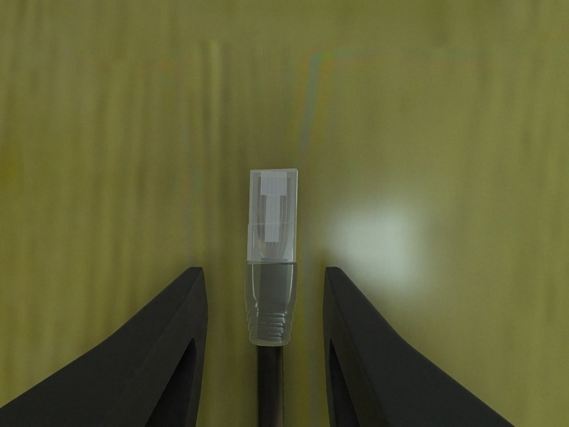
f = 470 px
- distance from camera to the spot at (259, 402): 11.1 cm.
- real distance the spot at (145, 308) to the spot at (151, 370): 1.4 cm.
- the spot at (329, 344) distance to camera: 9.1 cm.
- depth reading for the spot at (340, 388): 8.7 cm.
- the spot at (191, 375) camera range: 8.9 cm.
